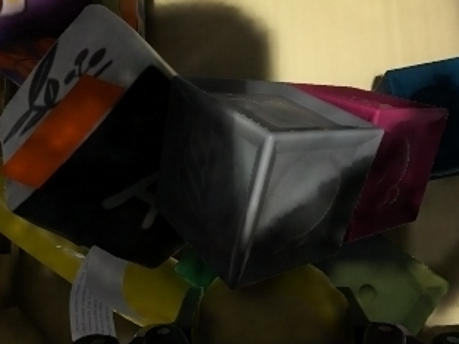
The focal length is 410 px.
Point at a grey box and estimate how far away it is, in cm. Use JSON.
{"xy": [245, 161], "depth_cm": 12.3}
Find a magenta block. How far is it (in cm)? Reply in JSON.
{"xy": [393, 192], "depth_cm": 17.6}
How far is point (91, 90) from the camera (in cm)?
13.5
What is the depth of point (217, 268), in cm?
13.6
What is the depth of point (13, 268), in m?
0.25
